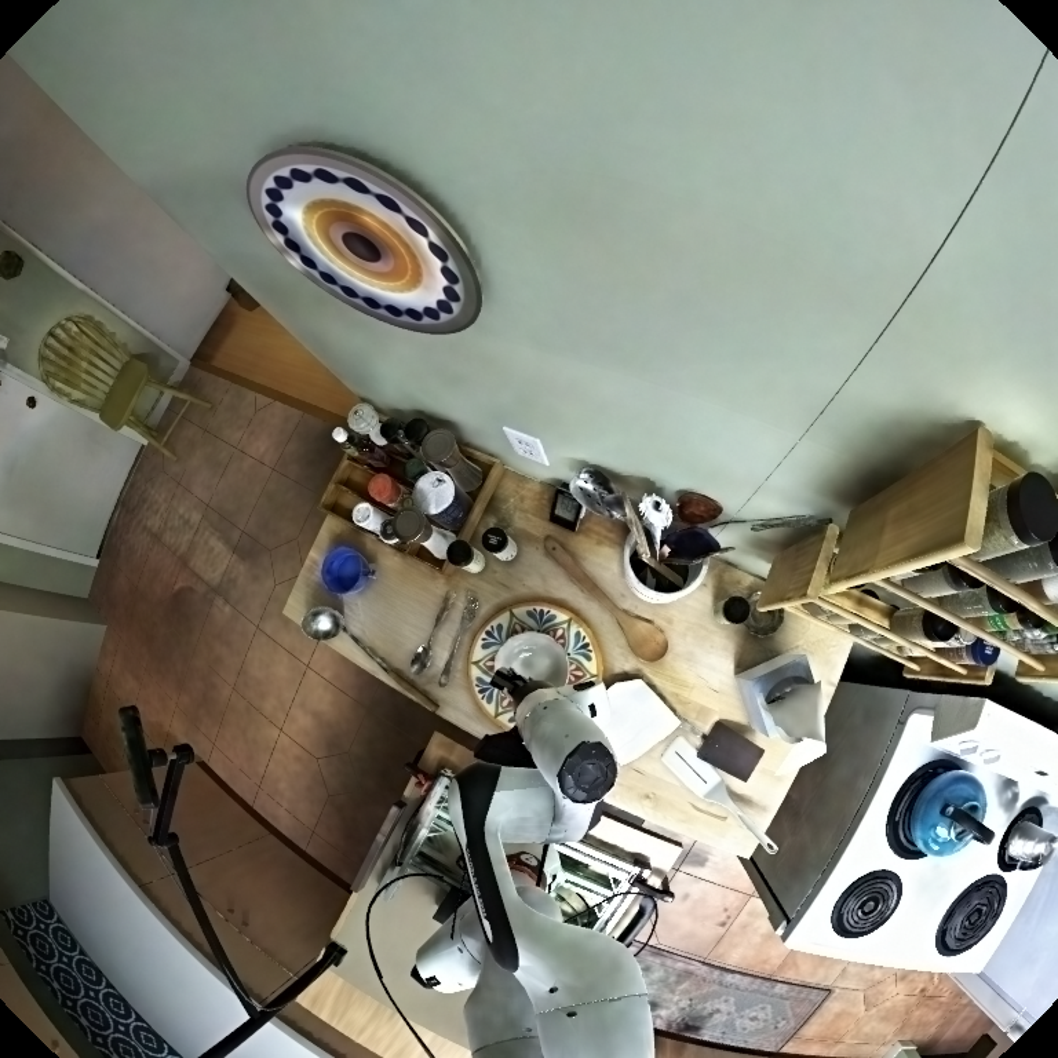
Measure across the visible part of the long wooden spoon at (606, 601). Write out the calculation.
Physical size: about 32.7 cm
Opposite edges: (546, 541), (662, 657)
Size in the image = sqrt((662 - 546)^2 + (657 - 541)^2) = 164 px
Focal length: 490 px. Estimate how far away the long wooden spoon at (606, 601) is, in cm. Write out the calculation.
Depth = focal length * physical size / size in the image = 490 * 32.7 / 164 = 97.7 cm
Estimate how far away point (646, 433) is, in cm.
55.7
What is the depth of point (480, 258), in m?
0.366
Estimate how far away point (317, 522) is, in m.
2.156
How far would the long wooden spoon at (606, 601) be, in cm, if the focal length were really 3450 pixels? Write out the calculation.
Depth = focal length * physical size / size in the image = 3450 * 32.7 / 164 = 687.9 cm
